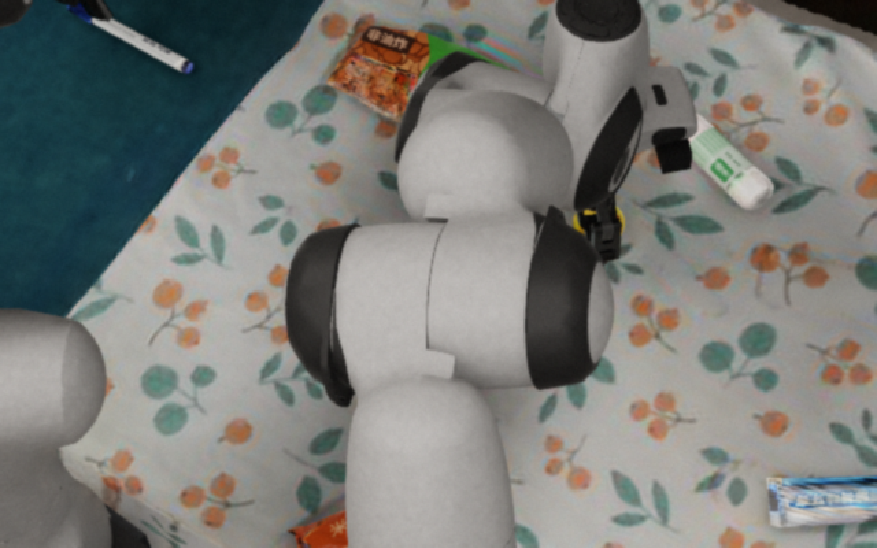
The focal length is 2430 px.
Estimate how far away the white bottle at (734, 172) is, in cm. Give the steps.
True size ≈ 9.0 cm
Edges: (697, 135), (764, 202)
Size in pixels = √((764 − 697)² + (202 − 135)²) = 95 px
Distance from the camera = focal length × true size ÷ size in pixels = 2430 × 9.0 ÷ 95 = 230.2 cm
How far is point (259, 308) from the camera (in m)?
2.242
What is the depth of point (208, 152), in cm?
232.8
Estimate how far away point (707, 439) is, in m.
2.146
